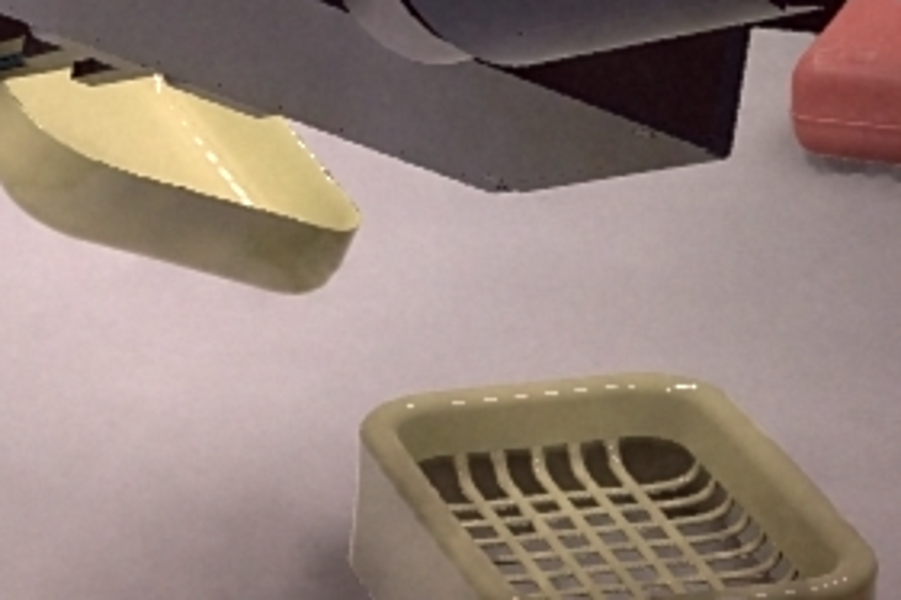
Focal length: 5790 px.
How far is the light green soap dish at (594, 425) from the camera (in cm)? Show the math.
True size: about 10.0 cm
Edge pixels: (355, 486), (816, 486)
Size in pixels = 816 - 355 = 461 px
Depth = focal length * true size / size in pixels = 5790 * 10.0 / 461 = 125.6 cm
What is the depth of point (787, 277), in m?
1.43
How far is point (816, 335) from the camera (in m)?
1.40
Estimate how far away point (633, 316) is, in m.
1.41
